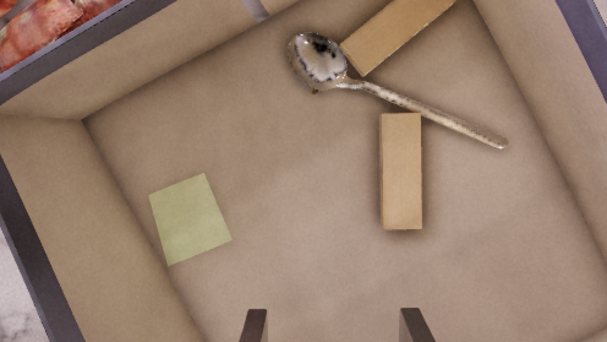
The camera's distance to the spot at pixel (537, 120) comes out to 32.4 centimeters.
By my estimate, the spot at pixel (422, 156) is 32.9 centimeters from the camera.
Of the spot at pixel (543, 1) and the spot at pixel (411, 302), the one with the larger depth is the spot at pixel (411, 302).
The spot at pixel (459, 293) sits 33.4 centimeters from the camera.
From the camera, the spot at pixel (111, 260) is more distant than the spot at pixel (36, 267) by 6.0 centimeters.
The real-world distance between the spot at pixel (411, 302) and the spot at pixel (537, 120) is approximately 14.9 centimeters.
